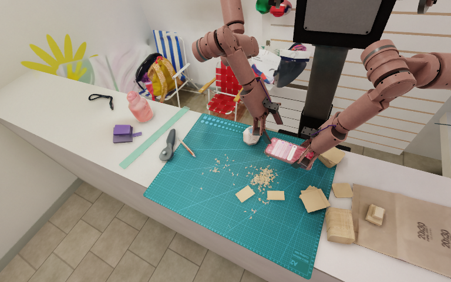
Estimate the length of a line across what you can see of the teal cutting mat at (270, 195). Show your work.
Physical span ~ 60.4 cm
Edge pixels: (176, 148), (323, 222)
Span in pixels = sqrt((323 - 176)**2 + (222 - 148)**2) = 165 px
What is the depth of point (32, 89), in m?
1.42
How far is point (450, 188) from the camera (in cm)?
65.2
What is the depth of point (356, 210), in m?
0.65
